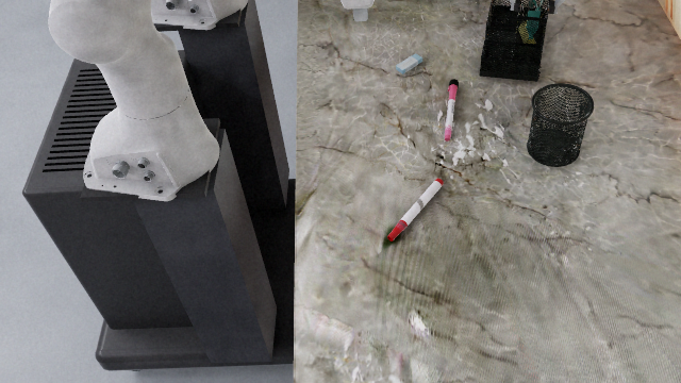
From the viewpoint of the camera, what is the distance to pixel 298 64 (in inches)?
50.70

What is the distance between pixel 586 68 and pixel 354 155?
0.450m

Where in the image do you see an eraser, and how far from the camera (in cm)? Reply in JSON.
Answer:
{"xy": [404, 68], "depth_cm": 124.1}

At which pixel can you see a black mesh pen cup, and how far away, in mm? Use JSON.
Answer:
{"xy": [551, 151], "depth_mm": 1052}

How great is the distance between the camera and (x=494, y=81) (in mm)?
1214

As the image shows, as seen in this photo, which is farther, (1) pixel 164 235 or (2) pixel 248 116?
(2) pixel 248 116

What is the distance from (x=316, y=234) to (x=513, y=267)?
28.7 centimetres

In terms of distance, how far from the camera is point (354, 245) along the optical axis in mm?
1007

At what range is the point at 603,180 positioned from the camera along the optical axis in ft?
3.440

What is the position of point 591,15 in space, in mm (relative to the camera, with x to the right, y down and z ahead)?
(477, -336, 1313)

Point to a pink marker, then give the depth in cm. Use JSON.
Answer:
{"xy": [449, 113], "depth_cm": 115.3}

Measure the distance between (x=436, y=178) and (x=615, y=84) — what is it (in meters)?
0.376

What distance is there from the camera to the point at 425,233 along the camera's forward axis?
39.79 inches

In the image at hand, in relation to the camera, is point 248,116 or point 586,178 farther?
point 248,116

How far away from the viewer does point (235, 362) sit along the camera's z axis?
1.562m

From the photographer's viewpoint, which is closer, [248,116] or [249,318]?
[249,318]

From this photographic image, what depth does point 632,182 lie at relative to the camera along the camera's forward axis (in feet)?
3.417

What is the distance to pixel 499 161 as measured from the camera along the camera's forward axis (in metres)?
1.091

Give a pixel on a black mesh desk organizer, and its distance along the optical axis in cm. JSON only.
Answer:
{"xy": [501, 52], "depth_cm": 125.8}

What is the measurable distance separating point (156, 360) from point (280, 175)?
54.0 cm

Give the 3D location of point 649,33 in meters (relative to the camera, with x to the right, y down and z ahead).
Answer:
(0.567, -0.290, 1.264)
